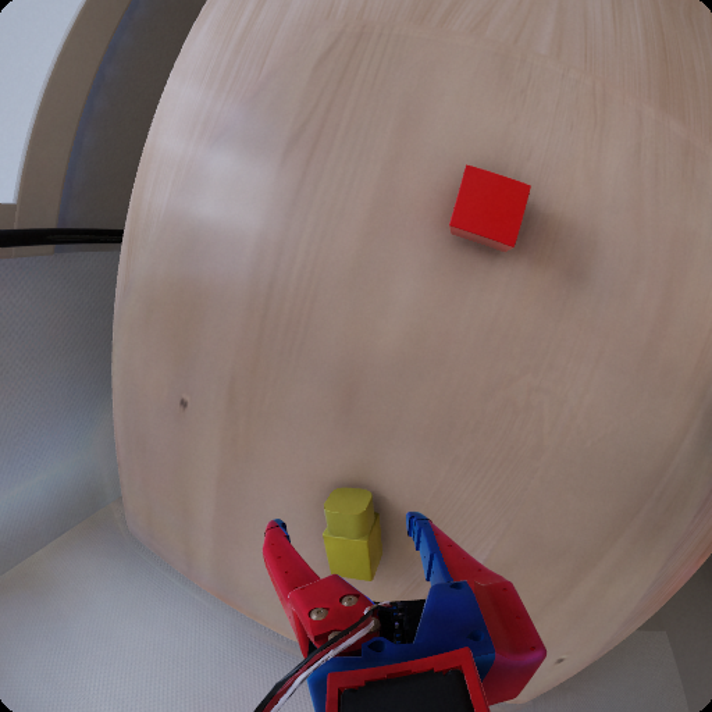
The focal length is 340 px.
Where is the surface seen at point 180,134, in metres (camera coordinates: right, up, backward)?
(-0.136, 0.172, -0.200)

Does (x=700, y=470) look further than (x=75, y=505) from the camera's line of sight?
No

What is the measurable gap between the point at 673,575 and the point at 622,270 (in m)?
0.268

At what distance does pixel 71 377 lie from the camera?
13.70 inches

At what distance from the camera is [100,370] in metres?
0.398

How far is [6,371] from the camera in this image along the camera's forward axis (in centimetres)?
24.7

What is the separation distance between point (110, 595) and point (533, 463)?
0.527m

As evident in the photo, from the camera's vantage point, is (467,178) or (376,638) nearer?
(376,638)

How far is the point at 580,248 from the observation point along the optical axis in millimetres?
147

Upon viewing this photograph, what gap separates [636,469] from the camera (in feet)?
0.518

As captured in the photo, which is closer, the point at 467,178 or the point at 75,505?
the point at 467,178

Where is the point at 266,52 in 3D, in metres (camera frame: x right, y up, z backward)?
(-0.063, 0.214, -0.167)

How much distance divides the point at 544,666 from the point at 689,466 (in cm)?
26.4

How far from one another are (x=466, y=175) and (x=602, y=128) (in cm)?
10.1

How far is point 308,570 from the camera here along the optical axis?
10.7 cm

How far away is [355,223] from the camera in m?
0.180

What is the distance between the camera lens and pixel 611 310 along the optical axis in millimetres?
148

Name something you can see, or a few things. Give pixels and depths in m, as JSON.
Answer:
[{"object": "hollow yellow block", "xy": [363, 548], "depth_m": 0.191}, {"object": "red cube", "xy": [497, 223], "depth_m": 0.131}]
